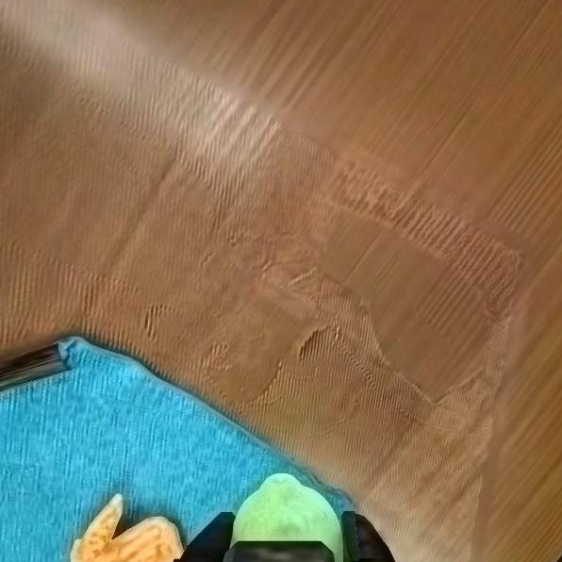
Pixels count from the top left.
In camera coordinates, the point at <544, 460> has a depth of twenty-two centimetres.
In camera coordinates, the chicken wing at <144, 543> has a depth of twenty-two centimetres.
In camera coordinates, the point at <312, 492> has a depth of sixteen centimetres.
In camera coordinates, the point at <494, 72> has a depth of twenty-two centimetres.
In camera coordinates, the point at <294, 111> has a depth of twenty-three centimetres.
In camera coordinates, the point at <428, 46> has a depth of twenty-two centimetres.
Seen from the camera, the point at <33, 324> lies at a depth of twenty-four centimetres.
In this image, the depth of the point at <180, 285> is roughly twenty-three centimetres.
